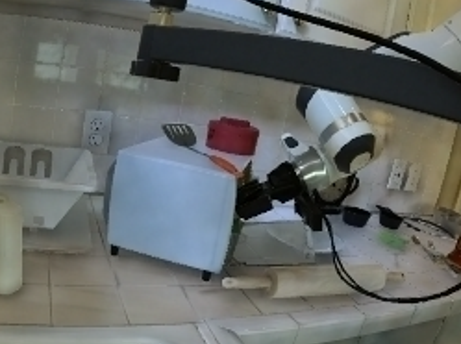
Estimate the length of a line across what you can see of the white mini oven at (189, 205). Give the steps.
Real size ~ 43.5 cm
Edge pixels: (105, 182), (312, 240)
Apparent size = sqrt((312 - 105)**2 + (240 - 182)**2) = 215 px
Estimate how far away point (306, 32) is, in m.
0.820
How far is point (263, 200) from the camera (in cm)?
72.5
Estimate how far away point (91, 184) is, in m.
0.730
